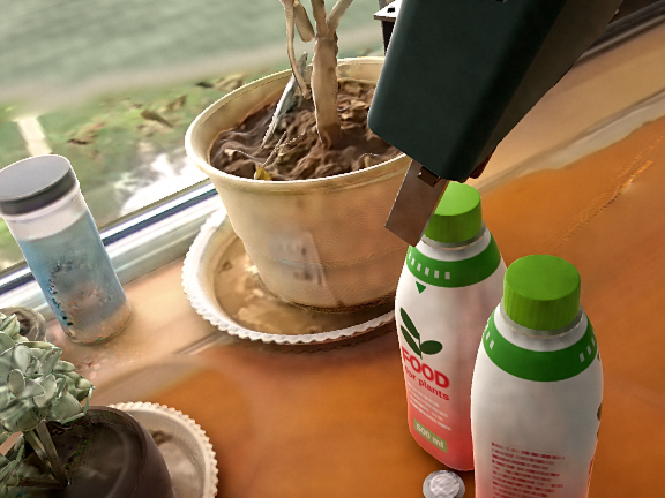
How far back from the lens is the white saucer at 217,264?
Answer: About 633 mm
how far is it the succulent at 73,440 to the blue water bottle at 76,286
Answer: About 148 mm
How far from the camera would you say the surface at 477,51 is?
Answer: About 199 mm
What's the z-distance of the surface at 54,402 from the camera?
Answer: About 353 mm
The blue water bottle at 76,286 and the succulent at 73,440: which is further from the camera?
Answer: The blue water bottle
